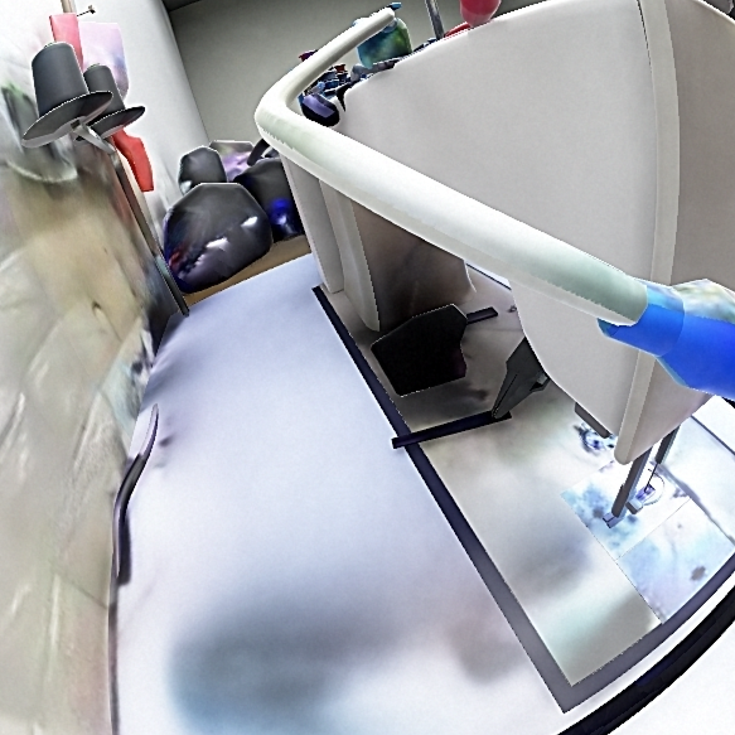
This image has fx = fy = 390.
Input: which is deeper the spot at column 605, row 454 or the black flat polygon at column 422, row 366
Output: The black flat polygon at column 422, row 366
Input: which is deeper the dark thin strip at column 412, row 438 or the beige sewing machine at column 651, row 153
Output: The dark thin strip
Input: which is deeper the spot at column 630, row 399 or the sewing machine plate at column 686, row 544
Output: The sewing machine plate at column 686, row 544
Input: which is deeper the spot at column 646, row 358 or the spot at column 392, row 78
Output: The spot at column 392, row 78
